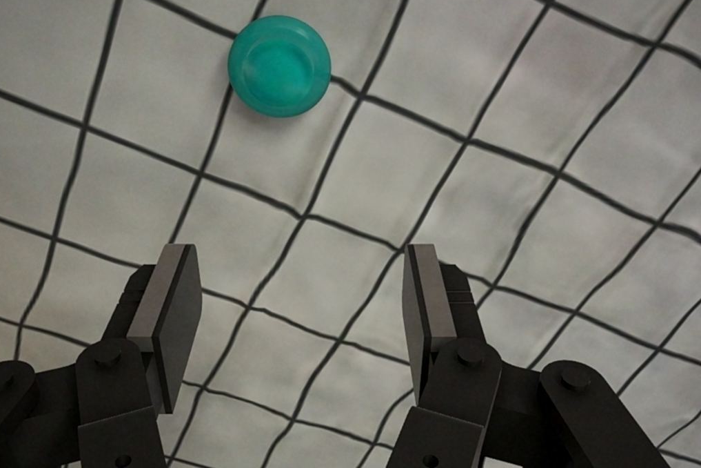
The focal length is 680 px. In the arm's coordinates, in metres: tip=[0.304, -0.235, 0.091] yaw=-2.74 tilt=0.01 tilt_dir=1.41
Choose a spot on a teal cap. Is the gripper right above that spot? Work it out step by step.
Teal cap: pixel (275, 80)
Spot straight below the gripper: (310, 170)
Error right in the picture ≈ -0.010 m
Error up in the picture ≈ 0.033 m
Picture right, in the arm's axes = (cos(yaw), sin(yaw)) = (cos(-2.74), sin(-2.74)) = (-0.920, -0.391)
Picture up, in the arm's axes = (-sin(yaw), cos(yaw)) = (0.391, -0.920)
Move = error right × picture right + error up × picture up = -0.010 × (-0.920, -0.391) + 0.033 × (0.391, -0.920) = (0.022, -0.026) m
New position = tip + move = (0.304, -0.235) + (0.022, -0.026) = (0.326, -0.261) m
Length of the move = √(0.022² + (-0.026)²) = 0.034 m
Lined up (within 0.02 m)? 0.034 ≥ 0.02, so no
